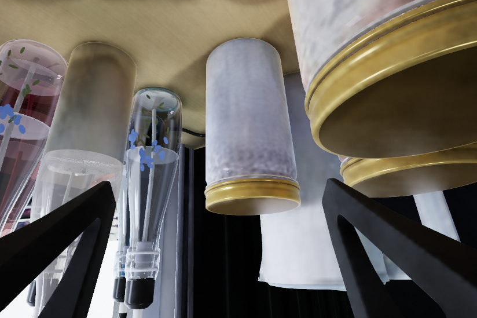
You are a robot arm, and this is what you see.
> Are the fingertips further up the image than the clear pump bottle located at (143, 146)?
no
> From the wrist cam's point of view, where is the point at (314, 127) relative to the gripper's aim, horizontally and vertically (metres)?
right: 0.038 m; up: 0.026 m
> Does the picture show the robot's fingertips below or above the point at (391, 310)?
above
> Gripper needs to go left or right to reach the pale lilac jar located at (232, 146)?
right
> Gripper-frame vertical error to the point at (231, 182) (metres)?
down: 0.071 m
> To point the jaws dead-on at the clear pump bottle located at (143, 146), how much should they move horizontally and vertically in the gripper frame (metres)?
left: 0.089 m; down: 0.101 m
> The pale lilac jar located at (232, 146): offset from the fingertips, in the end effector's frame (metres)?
right: 0.012 m; down: 0.054 m; forward: 0.112 m
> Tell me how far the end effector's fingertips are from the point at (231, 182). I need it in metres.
0.112 m
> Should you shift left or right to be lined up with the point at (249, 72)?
right
